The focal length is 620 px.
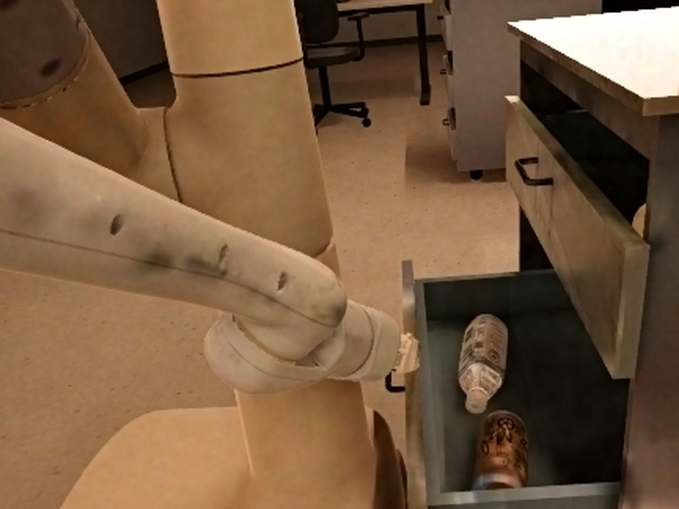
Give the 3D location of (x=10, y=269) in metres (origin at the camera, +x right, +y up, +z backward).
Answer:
(-0.188, -0.009, -0.375)

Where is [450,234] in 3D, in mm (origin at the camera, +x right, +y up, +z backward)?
(433, 76, -2379)

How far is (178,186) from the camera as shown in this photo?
2.202 ft

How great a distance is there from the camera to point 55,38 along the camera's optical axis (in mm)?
473

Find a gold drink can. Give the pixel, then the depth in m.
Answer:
(505, 448), 0.716 m

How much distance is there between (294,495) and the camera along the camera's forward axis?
2.747 feet

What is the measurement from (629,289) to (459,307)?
2.058 ft

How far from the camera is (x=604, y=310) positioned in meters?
0.53

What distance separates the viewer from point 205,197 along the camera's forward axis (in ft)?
2.24

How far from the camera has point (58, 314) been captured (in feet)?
7.18

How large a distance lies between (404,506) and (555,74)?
0.70m

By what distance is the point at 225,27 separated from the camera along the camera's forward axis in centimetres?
61.0

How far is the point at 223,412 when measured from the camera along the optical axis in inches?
43.45

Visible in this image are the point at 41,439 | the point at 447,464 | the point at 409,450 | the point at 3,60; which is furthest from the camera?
the point at 41,439

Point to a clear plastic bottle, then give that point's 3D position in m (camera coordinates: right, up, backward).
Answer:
(484, 344), at (0.218, -0.135, -0.906)

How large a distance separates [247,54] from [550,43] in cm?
34.3

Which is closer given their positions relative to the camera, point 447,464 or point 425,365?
point 447,464

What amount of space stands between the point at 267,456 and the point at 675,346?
1.745 ft

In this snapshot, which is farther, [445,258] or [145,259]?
[445,258]
